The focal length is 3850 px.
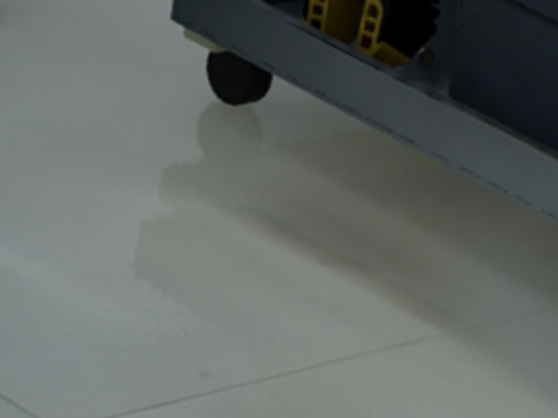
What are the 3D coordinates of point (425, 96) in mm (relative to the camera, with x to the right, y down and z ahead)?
(105, -81, 2765)

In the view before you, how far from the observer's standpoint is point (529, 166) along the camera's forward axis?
2.695m

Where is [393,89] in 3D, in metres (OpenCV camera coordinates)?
(0.083, -0.087, 2.789)

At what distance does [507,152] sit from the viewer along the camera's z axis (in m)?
2.709

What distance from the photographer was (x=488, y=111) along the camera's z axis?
2781mm

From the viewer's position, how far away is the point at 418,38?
9.366ft

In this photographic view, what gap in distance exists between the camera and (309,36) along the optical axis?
9.349ft

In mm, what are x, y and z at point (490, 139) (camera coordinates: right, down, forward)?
(150, -49, 2721)

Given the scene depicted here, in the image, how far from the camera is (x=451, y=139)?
2751mm

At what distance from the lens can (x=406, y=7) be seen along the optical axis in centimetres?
283.7

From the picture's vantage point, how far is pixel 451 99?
276.0 centimetres

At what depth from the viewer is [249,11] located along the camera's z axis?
114.02 inches
